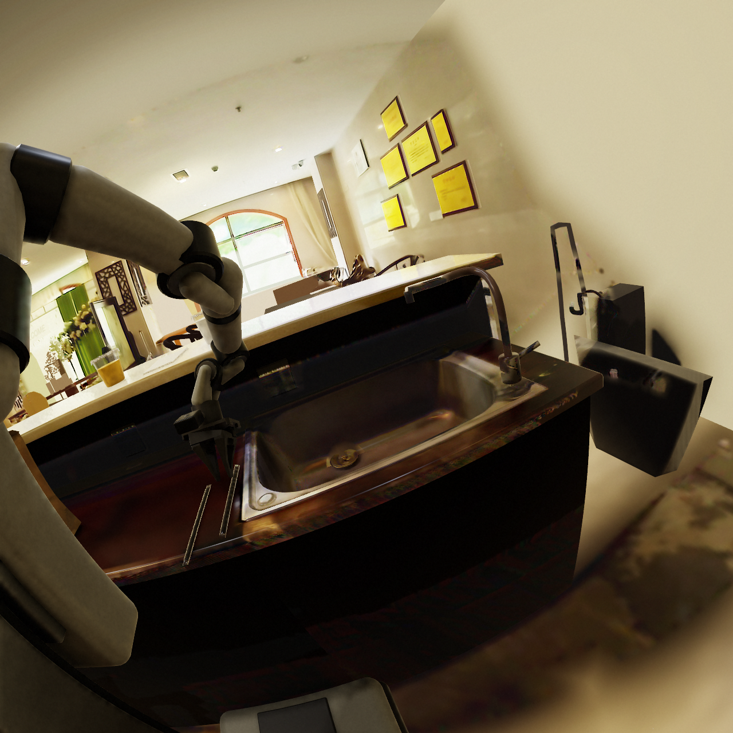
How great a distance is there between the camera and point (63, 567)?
0.211 meters

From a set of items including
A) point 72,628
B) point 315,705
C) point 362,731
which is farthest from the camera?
point 315,705

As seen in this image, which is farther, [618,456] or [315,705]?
[618,456]

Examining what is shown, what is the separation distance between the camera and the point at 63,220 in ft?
0.726

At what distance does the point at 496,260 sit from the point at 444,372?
330mm

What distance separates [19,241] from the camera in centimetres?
17.6

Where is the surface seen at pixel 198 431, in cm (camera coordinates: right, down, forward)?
(-30.3, 11.7, 59.7)

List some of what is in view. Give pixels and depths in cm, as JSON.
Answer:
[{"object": "sink", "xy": [426, 385], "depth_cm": 100.2}, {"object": "black box", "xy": [656, 420], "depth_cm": 101.5}]

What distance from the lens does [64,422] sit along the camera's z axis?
66.2cm

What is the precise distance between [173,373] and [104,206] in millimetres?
535

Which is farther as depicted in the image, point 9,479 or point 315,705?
point 315,705

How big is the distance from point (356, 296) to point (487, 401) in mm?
373

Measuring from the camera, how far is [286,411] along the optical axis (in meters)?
0.917

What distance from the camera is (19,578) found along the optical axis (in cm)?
16.4

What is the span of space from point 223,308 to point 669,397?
131.0 centimetres

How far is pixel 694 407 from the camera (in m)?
0.925

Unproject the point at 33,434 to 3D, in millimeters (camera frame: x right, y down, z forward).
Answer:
(-857, 176, 637)

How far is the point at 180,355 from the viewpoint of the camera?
0.808 m
